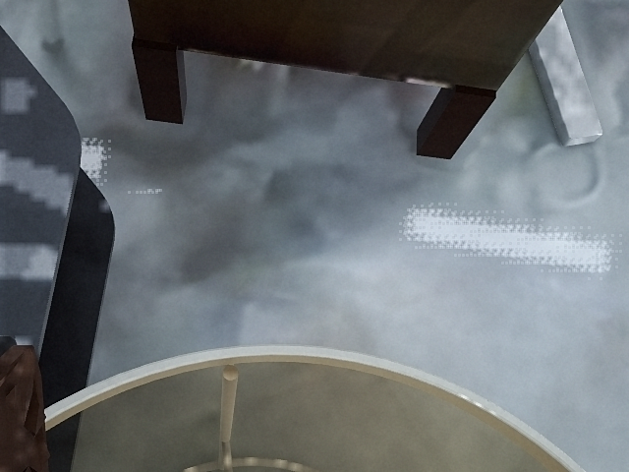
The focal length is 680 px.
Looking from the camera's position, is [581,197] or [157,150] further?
[581,197]

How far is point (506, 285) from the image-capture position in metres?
1.009

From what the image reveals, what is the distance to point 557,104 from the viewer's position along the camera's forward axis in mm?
1095

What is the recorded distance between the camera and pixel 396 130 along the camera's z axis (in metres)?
1.071

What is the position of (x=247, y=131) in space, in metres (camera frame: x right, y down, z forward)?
(-0.103, -0.159, 1.035)

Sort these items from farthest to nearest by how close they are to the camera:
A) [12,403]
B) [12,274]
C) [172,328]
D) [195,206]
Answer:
1. [195,206]
2. [172,328]
3. [12,274]
4. [12,403]

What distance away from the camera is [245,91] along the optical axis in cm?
105.7

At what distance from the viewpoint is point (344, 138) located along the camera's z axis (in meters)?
1.054

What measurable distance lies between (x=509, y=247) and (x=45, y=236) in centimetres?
69.7

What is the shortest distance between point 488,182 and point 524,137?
0.107 meters

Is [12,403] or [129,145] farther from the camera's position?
[129,145]

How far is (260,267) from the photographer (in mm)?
967

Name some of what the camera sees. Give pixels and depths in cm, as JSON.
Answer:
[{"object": "white power strip", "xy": [569, 96], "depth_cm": 110.2}]

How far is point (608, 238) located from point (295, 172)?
499 millimetres

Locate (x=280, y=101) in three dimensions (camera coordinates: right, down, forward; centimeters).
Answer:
(-5.3, -20.9, 106.0)

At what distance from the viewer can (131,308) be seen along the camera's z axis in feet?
3.030

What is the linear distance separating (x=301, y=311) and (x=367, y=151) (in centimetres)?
27.4

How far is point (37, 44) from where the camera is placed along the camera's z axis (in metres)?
1.035
